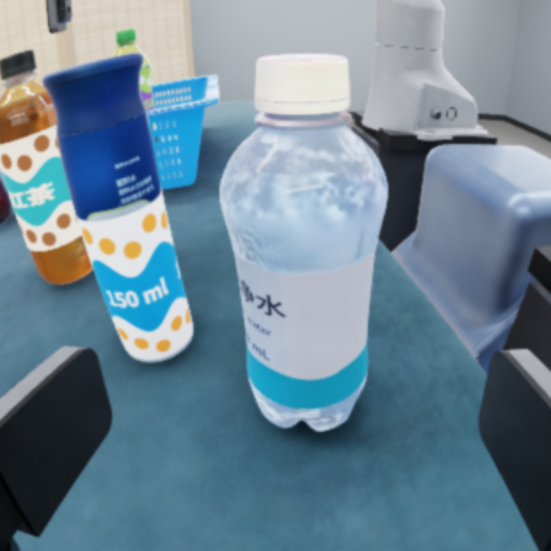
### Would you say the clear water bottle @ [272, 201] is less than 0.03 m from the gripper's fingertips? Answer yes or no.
no

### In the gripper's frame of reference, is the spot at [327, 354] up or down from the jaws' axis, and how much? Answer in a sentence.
For the arm to point straight at the spot at [327, 354], its up/down shift in the end effector's frame is 0.026 m down.

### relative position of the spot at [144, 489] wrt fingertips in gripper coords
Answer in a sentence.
For the tool tip to get to the spot at [144, 489], move it 0.078 m to the left, 0.095 m down and 0.050 m forward.

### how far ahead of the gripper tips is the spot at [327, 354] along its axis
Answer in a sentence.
Only counting the approach direction, the spot at [327, 354] is forward of the fingertip plane by 0.064 m.

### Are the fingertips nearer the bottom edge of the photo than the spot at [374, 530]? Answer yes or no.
No.

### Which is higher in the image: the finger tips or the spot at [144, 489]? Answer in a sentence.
In the image, the finger tips appear higher than the spot at [144, 489].

